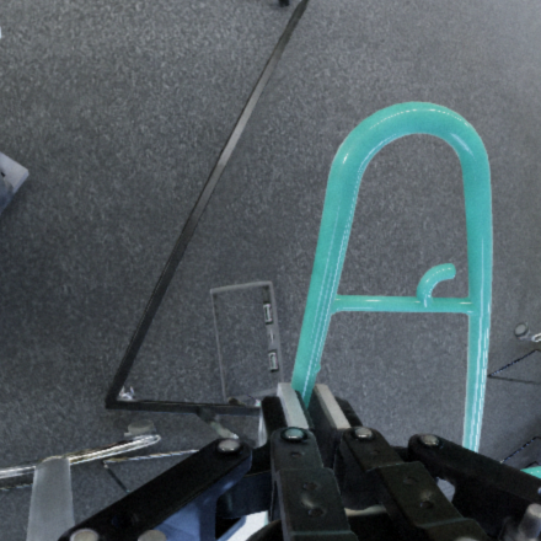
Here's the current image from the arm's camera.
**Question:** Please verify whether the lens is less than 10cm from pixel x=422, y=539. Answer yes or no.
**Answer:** Yes.

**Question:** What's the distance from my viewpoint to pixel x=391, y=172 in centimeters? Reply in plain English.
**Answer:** As far as I can tell, pixel x=391, y=172 is 162.2cm from the camera.

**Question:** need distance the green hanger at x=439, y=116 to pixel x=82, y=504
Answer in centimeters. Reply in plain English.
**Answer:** distance from the green hanger at x=439, y=116 to pixel x=82, y=504 is roughly 133.6cm

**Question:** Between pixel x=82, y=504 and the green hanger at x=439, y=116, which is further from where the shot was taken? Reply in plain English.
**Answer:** Of the two, the green hanger at x=439, y=116 and pixel x=82, y=504, the farther is pixel x=82, y=504.

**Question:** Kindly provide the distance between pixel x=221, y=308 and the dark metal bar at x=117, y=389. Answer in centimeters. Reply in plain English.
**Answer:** Pixel x=221, y=308 and the dark metal bar at x=117, y=389 sit about 40.6cm from each other.

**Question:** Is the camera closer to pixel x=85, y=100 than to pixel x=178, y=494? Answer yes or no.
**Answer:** No.

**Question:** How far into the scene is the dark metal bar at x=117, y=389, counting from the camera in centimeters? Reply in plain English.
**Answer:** The dark metal bar at x=117, y=389 sits 101.8cm from the camera.

